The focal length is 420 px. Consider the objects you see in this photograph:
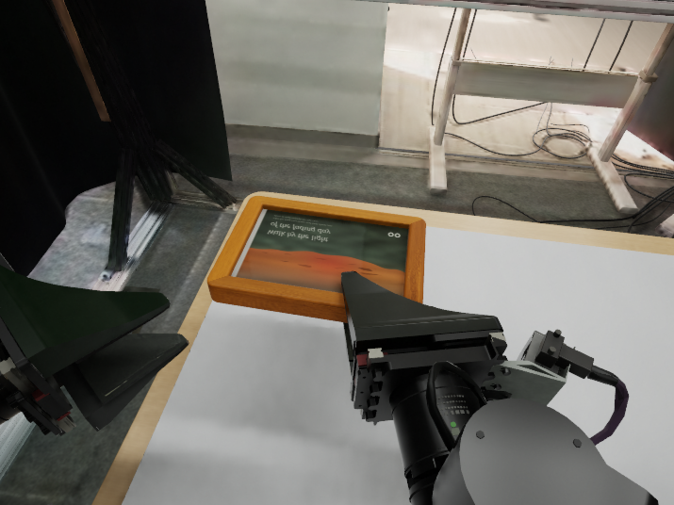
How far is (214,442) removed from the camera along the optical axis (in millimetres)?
403

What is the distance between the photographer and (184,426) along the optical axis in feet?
1.355

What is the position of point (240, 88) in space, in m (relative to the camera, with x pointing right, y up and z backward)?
(-0.399, 0.684, -1.768)

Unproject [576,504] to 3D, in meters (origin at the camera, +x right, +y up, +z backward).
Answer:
(0.086, -0.090, -0.148)

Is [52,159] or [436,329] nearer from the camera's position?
[436,329]

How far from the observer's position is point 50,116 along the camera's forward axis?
4.566 feet

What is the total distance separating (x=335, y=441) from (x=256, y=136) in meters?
1.704

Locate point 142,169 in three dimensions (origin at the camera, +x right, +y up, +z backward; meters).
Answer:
(-0.666, 0.286, -1.460)

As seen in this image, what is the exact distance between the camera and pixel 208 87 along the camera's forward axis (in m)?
1.430

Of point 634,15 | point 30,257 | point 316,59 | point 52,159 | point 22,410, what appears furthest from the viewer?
point 316,59

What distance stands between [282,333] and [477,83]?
1.569 metres

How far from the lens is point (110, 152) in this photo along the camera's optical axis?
5.186 ft

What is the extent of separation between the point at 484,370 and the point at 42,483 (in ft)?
3.437

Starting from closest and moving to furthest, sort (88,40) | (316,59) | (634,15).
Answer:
(634,15) → (88,40) → (316,59)

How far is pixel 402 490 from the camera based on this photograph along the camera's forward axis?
14.87 inches

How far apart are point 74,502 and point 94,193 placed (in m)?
1.100

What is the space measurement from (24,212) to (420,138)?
5.095 ft

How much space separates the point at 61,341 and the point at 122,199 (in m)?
1.181

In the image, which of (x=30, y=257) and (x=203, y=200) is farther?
(x=203, y=200)

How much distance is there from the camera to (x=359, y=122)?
1829 millimetres

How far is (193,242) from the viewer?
4.706 ft

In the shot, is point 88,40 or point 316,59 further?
point 316,59

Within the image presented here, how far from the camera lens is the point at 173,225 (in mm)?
1491
